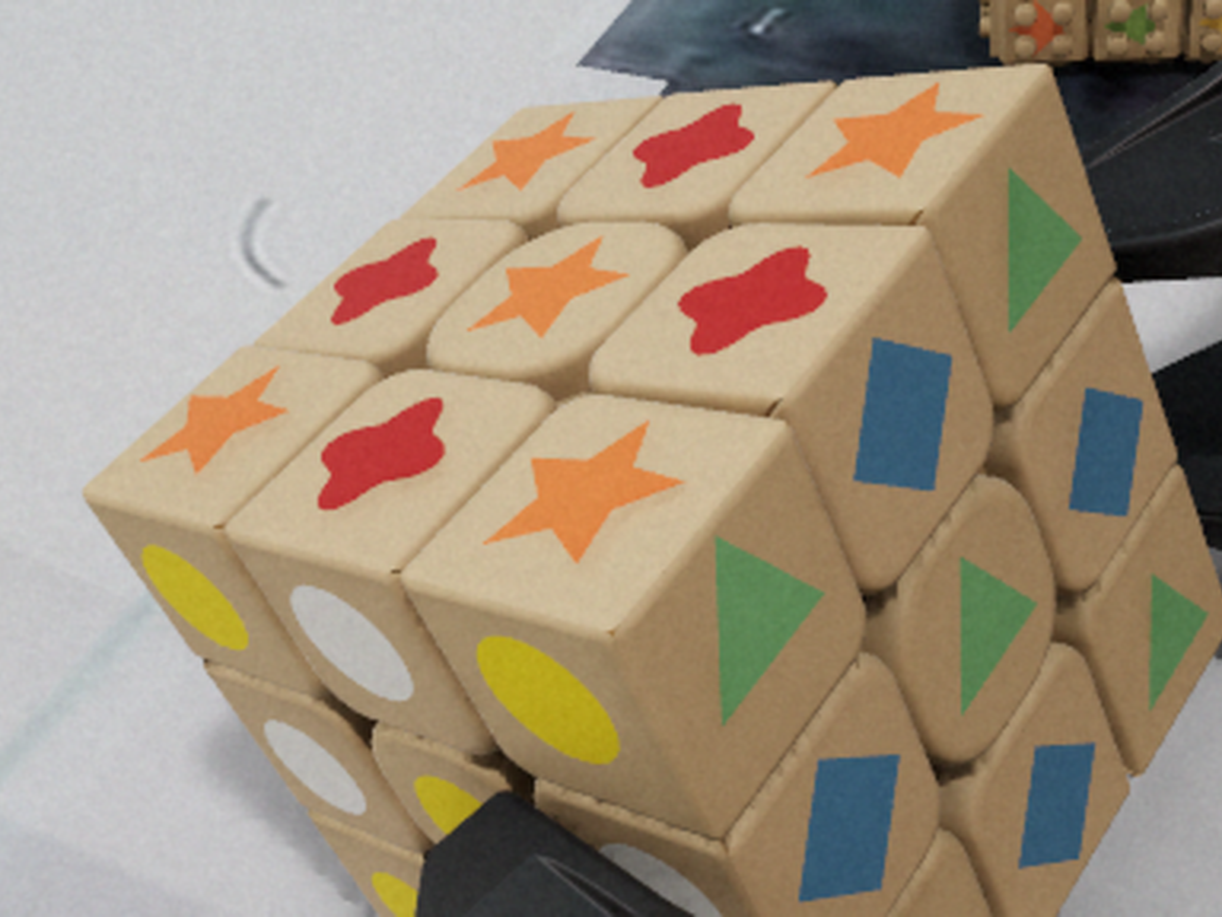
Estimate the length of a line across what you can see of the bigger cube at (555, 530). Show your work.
Actual size ≈ 13.0 cm
Edges: (130, 566), (1186, 478)
Size in the image = √((1186 - 130)² + (566 - 478)²) = 1060 px
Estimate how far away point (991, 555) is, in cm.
19.7
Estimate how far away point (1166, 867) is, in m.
0.251
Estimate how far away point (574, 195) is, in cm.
22.5
